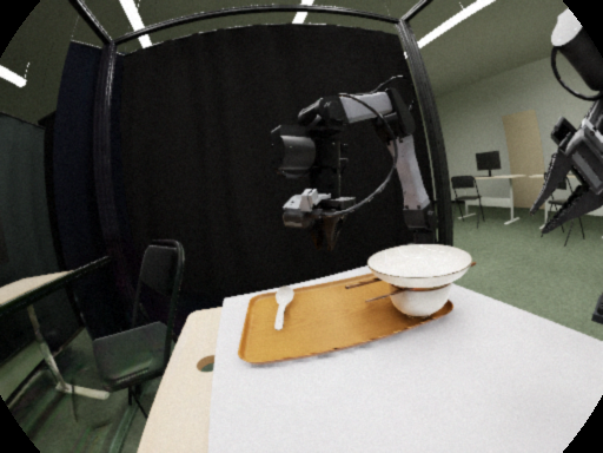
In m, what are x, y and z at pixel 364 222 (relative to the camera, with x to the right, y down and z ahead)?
(0.397, -0.026, 1.462)

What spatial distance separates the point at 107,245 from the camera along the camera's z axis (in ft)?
3.216

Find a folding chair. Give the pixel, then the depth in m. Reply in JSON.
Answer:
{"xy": [156, 341], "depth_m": 0.721}

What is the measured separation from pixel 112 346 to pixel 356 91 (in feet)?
6.205

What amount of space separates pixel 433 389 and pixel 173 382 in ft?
1.236

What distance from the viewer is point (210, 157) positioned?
1.236 metres

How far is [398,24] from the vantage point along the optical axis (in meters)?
1.203

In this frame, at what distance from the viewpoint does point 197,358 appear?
0.362 m

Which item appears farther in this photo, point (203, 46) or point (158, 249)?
point (203, 46)

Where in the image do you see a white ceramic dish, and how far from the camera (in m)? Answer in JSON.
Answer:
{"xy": [401, 268], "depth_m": 0.393}

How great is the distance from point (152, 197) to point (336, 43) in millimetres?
1572

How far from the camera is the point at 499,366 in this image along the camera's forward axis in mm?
186

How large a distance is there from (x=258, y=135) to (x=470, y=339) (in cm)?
135.4

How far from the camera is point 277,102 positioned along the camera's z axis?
4.207 ft

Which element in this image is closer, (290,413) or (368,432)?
(368,432)

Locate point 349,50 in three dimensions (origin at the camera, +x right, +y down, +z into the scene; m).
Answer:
(0.336, -1.240, 1.333)

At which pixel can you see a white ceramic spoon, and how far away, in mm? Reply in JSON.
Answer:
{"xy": [282, 295], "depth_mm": 517}

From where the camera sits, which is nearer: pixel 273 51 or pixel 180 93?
pixel 180 93

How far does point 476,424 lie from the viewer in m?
0.129

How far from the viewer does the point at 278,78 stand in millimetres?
1275
